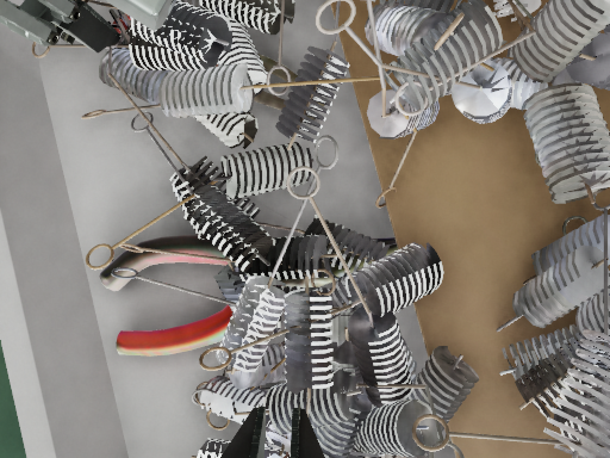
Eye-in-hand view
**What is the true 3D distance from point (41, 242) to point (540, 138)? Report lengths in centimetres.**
About 23.8 cm, straight-line.

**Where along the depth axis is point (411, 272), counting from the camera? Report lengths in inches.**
Its depth is about 9.8 in.

